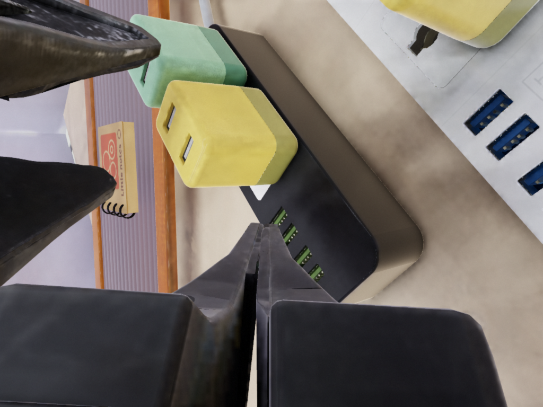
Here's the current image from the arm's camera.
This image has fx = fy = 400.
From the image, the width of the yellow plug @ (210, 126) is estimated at 6 centimeters.
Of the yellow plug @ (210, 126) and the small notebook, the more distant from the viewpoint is the small notebook.
